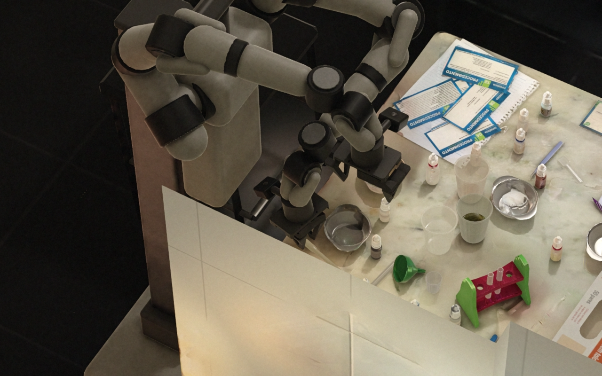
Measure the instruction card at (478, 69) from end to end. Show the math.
Physical size ≈ 14.0 cm
Edge pixels: (448, 60), (513, 79)
Size in pixels = √((513 − 448)² + (79 − 60)²) = 68 px
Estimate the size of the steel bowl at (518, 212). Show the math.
Physical size ≈ 9.2 cm
Edge pixels: (491, 193), (537, 201)
Size in pixels = √((537 − 491)² + (201 − 193)²) = 47 px
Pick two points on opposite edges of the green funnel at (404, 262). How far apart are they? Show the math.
Physical size ≈ 5.0 cm
Edge pixels: (400, 254), (411, 277)
Size in pixels = √((411 − 400)² + (277 − 254)²) = 25 px
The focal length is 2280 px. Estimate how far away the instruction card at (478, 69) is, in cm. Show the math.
Depth = focal length × physical size ÷ size in pixels = 2280 × 14.0 ÷ 68 = 469.4 cm
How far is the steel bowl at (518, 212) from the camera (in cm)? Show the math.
Depth = focal length × physical size ÷ size in pixels = 2280 × 9.2 ÷ 47 = 446.3 cm
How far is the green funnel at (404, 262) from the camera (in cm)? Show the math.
Depth = focal length × physical size ÷ size in pixels = 2280 × 5.0 ÷ 25 = 456.0 cm
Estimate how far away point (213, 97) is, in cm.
414.6
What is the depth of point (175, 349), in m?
4.998
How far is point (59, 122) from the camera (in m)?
5.657
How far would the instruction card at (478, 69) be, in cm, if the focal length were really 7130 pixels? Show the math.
Depth = focal length × physical size ÷ size in pixels = 7130 × 14.0 ÷ 68 = 1467.9 cm
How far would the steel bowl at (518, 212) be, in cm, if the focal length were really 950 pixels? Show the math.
Depth = focal length × physical size ÷ size in pixels = 950 × 9.2 ÷ 47 = 186.0 cm
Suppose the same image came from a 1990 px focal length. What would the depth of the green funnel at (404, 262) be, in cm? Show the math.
Depth = focal length × physical size ÷ size in pixels = 1990 × 5.0 ÷ 25 = 398.0 cm
